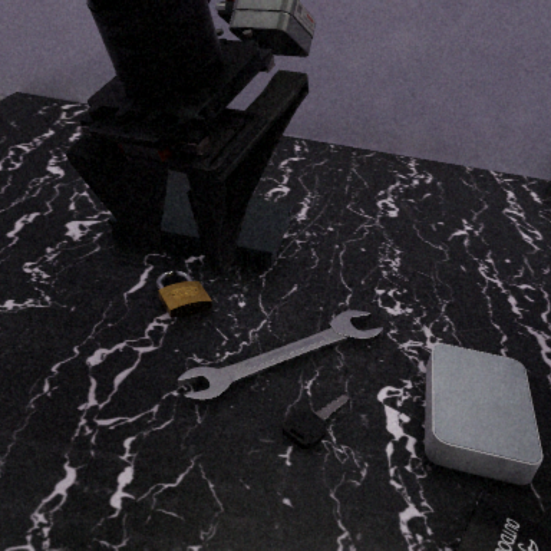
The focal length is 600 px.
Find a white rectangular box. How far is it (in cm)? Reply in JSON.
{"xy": [471, 401], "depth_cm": 41.3}
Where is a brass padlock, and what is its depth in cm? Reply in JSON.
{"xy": [172, 299], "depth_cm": 49.3}
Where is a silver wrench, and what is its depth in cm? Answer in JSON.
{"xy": [337, 330], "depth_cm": 49.0}
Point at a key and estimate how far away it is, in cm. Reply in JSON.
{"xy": [307, 431], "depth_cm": 39.7}
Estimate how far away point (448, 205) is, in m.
0.731
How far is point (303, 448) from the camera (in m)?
0.390
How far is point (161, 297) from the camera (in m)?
0.501
